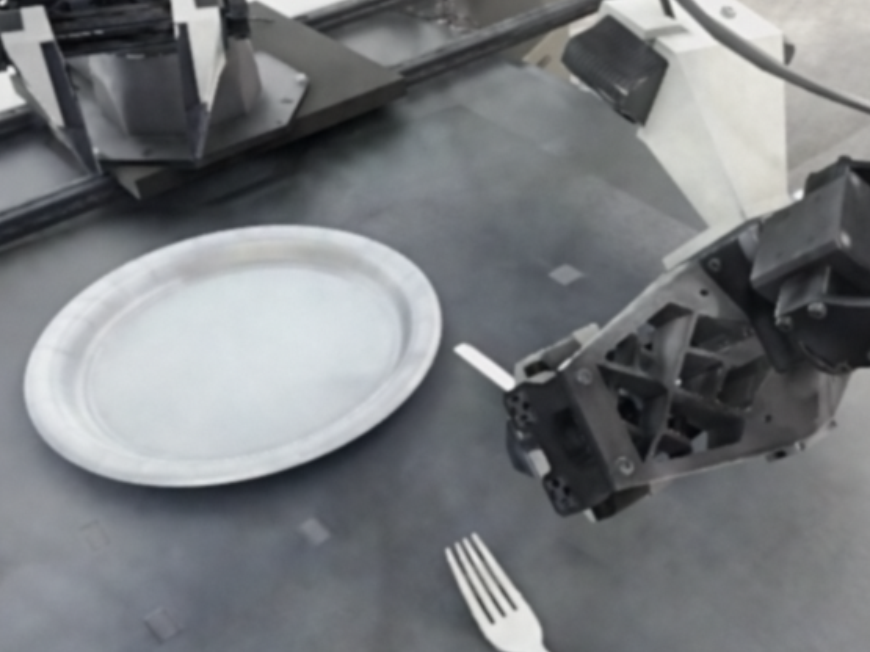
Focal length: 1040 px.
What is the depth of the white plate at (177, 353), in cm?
63.8
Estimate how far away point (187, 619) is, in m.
0.53
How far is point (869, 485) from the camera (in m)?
0.59
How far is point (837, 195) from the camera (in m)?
0.29
